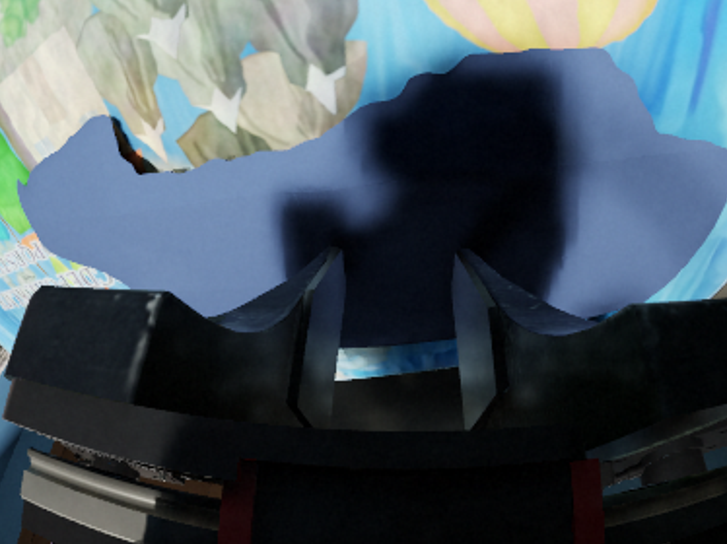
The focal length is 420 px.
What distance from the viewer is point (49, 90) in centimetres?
13.1

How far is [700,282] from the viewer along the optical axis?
0.17 meters

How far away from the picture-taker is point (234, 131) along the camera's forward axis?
142mm

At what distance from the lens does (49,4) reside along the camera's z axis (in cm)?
10.5

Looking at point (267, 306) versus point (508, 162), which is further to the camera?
point (508, 162)

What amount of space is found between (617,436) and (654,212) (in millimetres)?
124

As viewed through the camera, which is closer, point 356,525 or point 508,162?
point 356,525

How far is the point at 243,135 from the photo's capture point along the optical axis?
0.469 feet

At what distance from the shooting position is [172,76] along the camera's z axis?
12.8cm

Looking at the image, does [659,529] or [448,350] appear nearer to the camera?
[659,529]

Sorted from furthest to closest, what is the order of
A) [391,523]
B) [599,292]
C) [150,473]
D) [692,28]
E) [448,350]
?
1. [150,473]
2. [448,350]
3. [599,292]
4. [692,28]
5. [391,523]

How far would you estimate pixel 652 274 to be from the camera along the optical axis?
148mm

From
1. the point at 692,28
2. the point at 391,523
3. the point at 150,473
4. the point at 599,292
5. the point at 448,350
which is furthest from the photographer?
the point at 150,473

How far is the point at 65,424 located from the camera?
3.2cm

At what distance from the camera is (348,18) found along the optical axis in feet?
0.36

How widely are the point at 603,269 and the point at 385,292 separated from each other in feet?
0.28

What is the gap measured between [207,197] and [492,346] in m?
0.10

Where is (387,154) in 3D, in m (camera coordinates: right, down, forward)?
(0.007, -0.035, 0.122)

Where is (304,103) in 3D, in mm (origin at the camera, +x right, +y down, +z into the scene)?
(-20, -56, 133)

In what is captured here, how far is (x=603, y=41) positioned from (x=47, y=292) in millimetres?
149

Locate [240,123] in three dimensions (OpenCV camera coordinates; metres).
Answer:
(-0.044, -0.052, 0.140)

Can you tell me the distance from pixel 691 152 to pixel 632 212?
31 millimetres

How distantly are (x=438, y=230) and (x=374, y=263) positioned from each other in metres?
0.03
